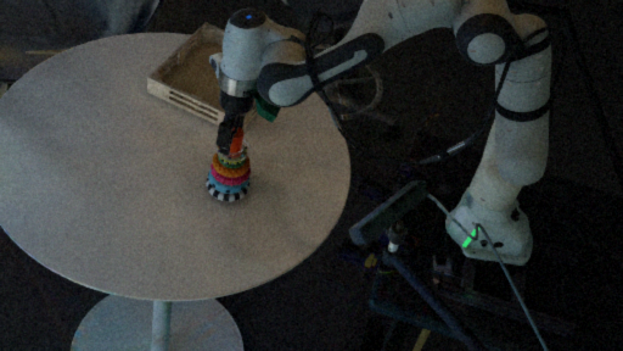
- The orange ring at (224, 170) vs point (503, 68), which is nearer the lens?
- Point (503, 68)
- Point (220, 276) vs point (444, 204), which is nearer the lens?
- Point (220, 276)
- Point (173, 293) vs point (410, 173), which is nearer the lens?
- Point (173, 293)
- Point (164, 319) vs point (180, 288), which is nearer the lens?
- Point (180, 288)
